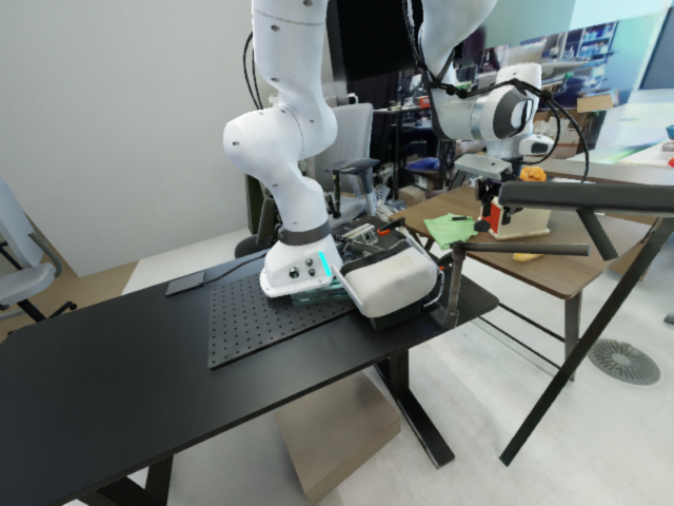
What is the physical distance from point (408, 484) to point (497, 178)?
102.2 cm

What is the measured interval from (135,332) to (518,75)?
3.468 feet

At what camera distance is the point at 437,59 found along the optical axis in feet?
1.57

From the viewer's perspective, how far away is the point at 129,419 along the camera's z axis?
490mm

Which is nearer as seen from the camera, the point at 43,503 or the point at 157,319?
the point at 43,503

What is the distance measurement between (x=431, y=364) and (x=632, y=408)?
2.317ft

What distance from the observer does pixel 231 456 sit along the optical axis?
1.08 m

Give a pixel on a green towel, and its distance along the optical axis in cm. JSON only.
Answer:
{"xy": [448, 233], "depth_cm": 85.5}

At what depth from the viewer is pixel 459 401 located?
3.633ft

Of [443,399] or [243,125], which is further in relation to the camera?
[443,399]

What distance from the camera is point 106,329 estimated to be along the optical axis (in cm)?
72.3

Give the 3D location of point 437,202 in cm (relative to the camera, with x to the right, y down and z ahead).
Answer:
(42.1, -20.9, 110.6)

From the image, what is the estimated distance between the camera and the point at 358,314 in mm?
625

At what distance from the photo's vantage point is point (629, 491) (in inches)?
31.74

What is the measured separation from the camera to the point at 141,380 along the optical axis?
0.56 m

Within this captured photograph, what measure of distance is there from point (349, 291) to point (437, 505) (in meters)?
0.87

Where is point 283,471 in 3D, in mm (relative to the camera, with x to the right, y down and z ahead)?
(-203, 832, 1007)
